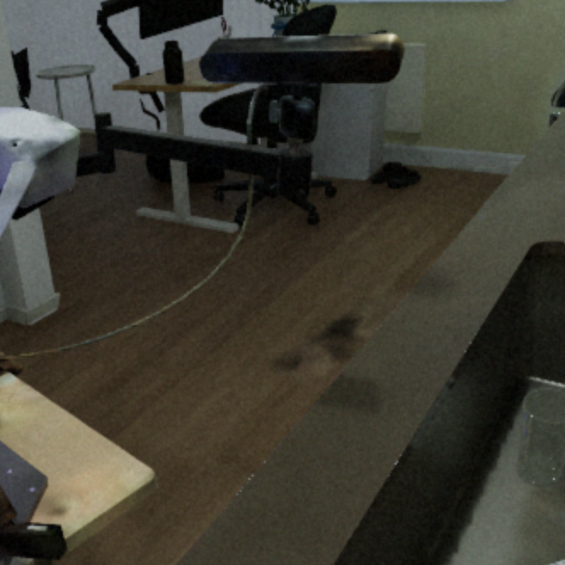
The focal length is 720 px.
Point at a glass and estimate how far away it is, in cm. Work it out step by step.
Position in the image: (547, 417)
Edge pixels: (542, 484), (552, 389)
Apparent size = sqrt((552 - 542)^2 + (484 - 389)^2) = 96 px
Real size ≈ 11.3 cm
Depth = focal length * real size / apparent size = 720 * 11.3 / 96 = 84.8 cm
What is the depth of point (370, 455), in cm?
60.2
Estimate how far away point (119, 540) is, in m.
1.772
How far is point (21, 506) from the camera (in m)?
0.702
